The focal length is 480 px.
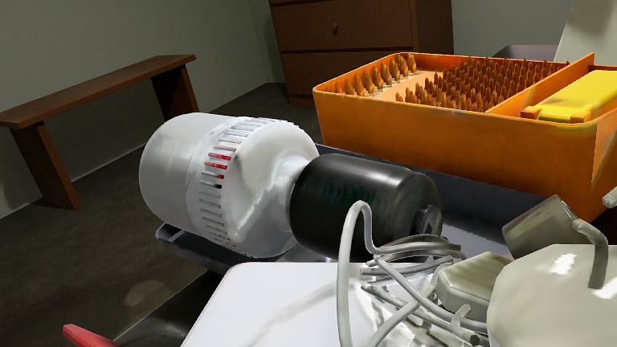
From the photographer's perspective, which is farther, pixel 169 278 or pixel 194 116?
pixel 169 278

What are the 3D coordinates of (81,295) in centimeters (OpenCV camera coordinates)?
(-77.1, 41.3, 161.5)

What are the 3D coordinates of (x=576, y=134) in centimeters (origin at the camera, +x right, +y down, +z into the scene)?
(9.7, -1.4, 17.2)

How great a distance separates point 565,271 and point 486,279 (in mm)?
30

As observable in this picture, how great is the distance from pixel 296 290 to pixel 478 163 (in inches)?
4.85

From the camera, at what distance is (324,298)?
0.116m

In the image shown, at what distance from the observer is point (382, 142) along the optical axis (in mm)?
250

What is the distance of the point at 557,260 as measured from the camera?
3.39 inches

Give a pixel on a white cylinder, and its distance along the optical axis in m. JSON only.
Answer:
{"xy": [229, 170], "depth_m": 0.177}

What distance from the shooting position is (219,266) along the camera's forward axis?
201mm

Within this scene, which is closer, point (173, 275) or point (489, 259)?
point (489, 259)

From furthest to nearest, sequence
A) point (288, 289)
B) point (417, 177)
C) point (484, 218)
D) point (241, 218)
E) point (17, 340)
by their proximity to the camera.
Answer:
1. point (17, 340)
2. point (484, 218)
3. point (241, 218)
4. point (417, 177)
5. point (288, 289)

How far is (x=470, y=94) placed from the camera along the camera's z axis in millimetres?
236

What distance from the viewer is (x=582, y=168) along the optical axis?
7.03 inches

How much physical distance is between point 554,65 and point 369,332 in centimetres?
19.7

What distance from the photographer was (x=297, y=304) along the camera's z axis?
0.114 meters

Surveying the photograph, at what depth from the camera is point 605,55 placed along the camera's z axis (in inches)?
14.58

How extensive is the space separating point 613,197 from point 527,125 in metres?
0.120
